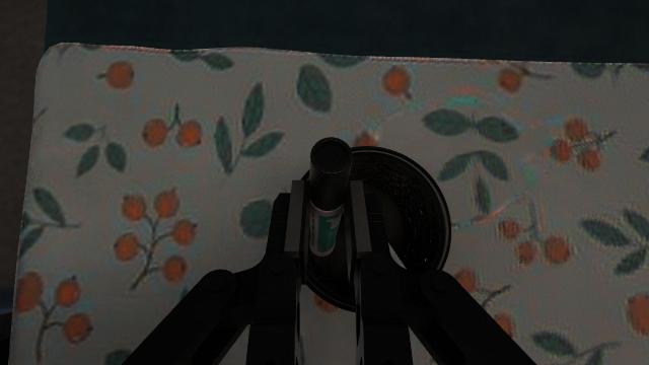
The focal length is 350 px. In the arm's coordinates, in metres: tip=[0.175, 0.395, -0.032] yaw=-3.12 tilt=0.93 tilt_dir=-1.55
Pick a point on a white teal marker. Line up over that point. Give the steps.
White teal marker: at (320, 246)
Going straight down, the gripper lands at: (326, 216)
Gap right in the image ≈ -0.003 m
Gap up in the image ≈ -0.018 m
Image right, in the arm's axes = (cos(yaw), sin(yaw)) = (cos(-3.12), sin(-3.12)) = (-1.000, -0.022)
Image up, in the arm's axes = (-sin(yaw), cos(yaw)) = (0.022, -1.000)
Move = gap right × image right + gap up × image up = -0.003 × (-1.000, -0.022) + (-0.018) × (0.022, -1.000) = (0.003, 0.018) m
Goal = tip + move = (0.175, 0.395) + (0.003, 0.018) = (0.178, 0.413) m
Length of the move = √(0.003² + 0.018²) = 0.018 m
Lined up already (within 0.02 m)? 0.018 < 0.02, so yes
